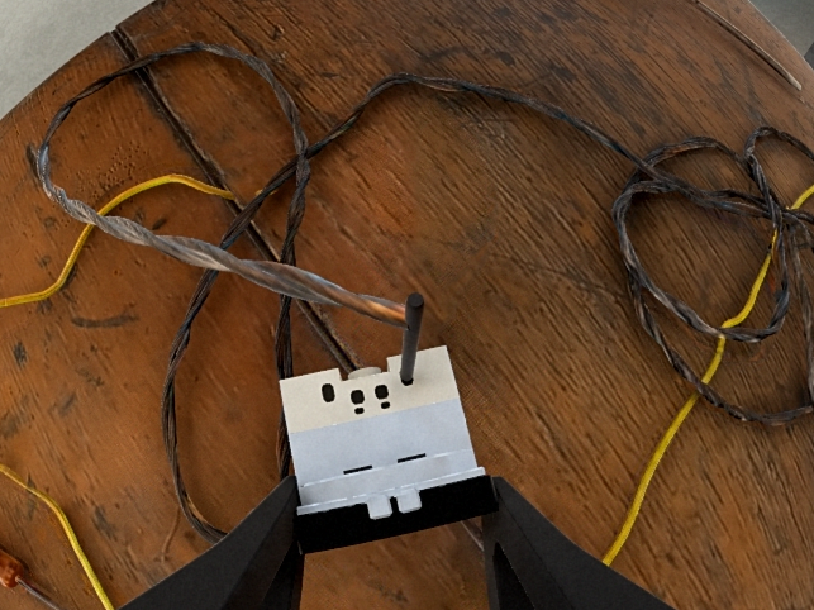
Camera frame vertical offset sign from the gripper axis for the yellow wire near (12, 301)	Up
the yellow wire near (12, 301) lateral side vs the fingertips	Left
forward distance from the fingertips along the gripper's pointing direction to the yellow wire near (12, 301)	61 mm
